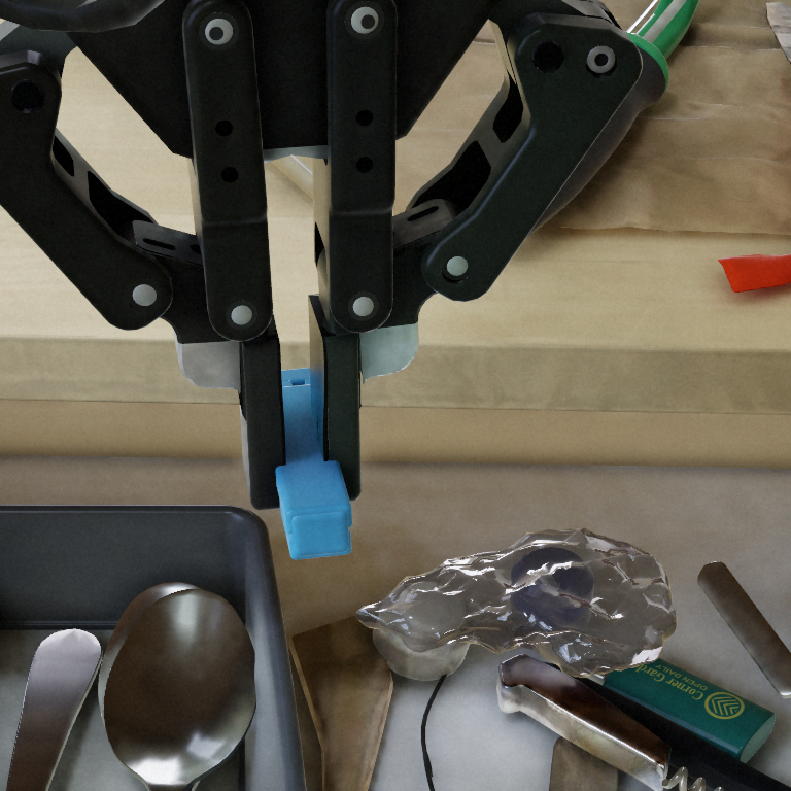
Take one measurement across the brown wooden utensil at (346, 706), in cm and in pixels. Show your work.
Real size ≈ 2.9 cm
Endpoints: (311, 714), (391, 696)
Size in pixels = √((391 − 311)² + (714 − 696)²) = 82 px
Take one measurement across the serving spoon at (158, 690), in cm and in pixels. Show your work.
Real size ≈ 4.9 cm
Endpoints: (105, 690), (255, 690)
Size in pixels = 255 − 105 = 150 px
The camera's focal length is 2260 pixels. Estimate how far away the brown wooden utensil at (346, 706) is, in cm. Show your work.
Distance = focal length × real size / size in pixels = 2260 × 2.9 / 82 = 79.9 cm
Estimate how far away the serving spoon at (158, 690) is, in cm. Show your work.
Distance = focal length × real size / size in pixels = 2260 × 4.9 / 150 = 73.8 cm
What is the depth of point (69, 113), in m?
0.717
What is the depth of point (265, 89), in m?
0.403
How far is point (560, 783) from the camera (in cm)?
73.7
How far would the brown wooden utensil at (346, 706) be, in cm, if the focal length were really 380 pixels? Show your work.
Distance = focal length × real size / size in pixels = 380 × 2.9 / 82 = 13.4 cm
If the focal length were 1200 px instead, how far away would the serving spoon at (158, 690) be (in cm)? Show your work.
Distance = focal length × real size / size in pixels = 1200 × 4.9 / 150 = 39.2 cm
